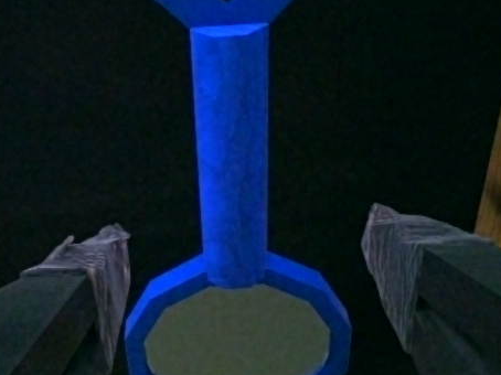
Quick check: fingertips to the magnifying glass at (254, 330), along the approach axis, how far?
1.9cm ahead.

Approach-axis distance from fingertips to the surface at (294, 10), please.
Still 17.5cm.

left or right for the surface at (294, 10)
Right, that's it.

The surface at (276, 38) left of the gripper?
no

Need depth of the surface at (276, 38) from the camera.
Somewhere near 30.7cm.

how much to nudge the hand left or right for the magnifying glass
My estimate is 0.7cm to the right.

